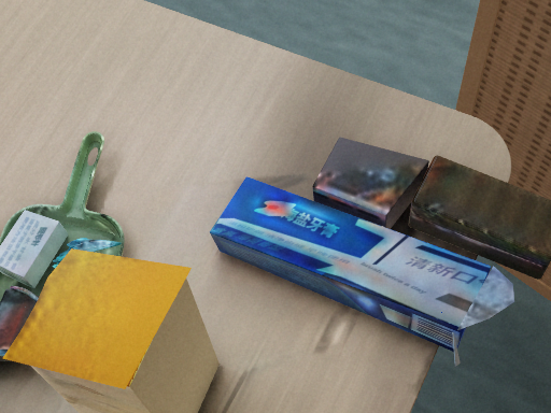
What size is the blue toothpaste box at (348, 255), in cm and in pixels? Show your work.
Physical span: about 23.3 cm
Opposite edges: (232, 198), (482, 320)
Span in the image = sqrt((482 - 232)^2 + (320 - 198)^2) = 278 px
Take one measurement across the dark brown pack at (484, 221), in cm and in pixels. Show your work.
Physical span: about 6.8 cm
Opposite edges: (472, 252), (501, 180)
Span in the image = sqrt((501 - 472)^2 + (252 - 180)^2) = 78 px
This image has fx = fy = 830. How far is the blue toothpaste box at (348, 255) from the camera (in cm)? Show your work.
Distance from the camera = focal length * physical span / span in the image = 830 * 23.3 / 278 = 69.6 cm
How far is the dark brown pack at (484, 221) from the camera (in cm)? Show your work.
Distance from the camera = focal length * physical span / span in the image = 830 * 6.8 / 78 = 72.4 cm
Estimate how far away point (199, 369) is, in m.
0.639
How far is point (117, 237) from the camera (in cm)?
75.4
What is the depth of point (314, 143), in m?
0.788
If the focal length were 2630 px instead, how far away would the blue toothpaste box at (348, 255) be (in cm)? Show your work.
Distance from the camera = focal length * physical span / span in the image = 2630 * 23.3 / 278 = 220.4 cm
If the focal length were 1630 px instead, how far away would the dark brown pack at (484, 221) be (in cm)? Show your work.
Distance from the camera = focal length * physical span / span in the image = 1630 * 6.8 / 78 = 142.1 cm
